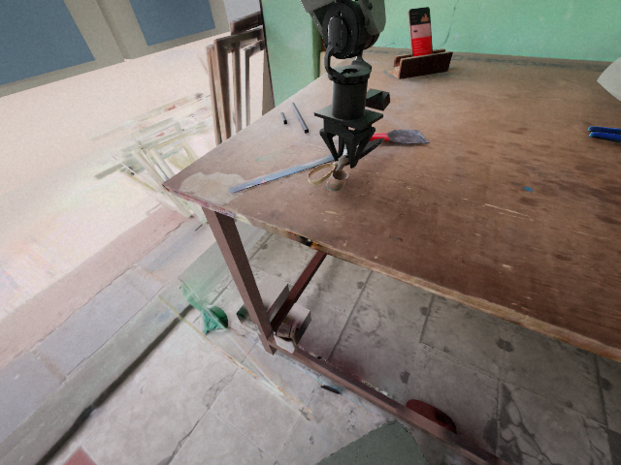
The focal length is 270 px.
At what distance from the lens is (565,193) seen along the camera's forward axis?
18.45 inches

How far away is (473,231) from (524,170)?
9.05 inches

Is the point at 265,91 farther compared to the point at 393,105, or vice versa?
the point at 265,91

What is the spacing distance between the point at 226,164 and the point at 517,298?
0.58 metres

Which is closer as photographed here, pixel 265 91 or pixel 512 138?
pixel 512 138

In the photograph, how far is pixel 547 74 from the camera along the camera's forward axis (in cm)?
89.0

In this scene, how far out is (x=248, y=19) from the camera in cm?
129.2

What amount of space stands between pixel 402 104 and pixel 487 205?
1.558 ft

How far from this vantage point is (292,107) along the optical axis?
80.0 cm

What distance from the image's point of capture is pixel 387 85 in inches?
35.42

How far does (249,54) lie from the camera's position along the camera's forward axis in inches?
56.02

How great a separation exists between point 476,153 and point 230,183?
52.9cm

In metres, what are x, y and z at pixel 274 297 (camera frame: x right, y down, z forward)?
(-0.139, 0.251, 1.025)

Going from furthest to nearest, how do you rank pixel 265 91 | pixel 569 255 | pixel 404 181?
pixel 265 91, pixel 404 181, pixel 569 255

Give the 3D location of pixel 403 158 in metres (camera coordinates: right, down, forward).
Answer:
(0.201, -0.161, 0.581)

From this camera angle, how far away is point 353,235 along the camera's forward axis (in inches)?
16.80

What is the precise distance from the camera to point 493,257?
381mm
